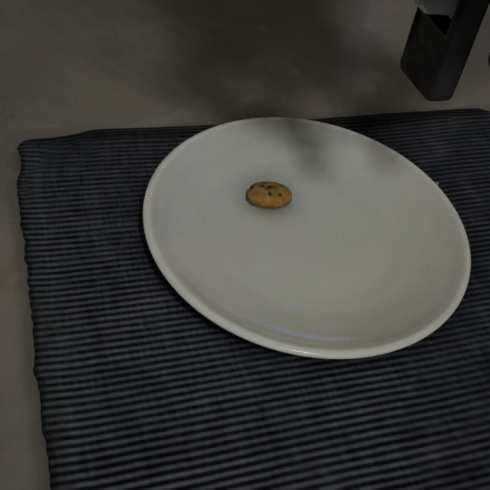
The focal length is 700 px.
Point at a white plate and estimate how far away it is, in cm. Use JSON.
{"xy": [352, 208], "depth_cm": 31.6}
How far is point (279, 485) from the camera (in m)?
0.228
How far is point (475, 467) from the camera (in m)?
0.242
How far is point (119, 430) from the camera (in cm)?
23.3
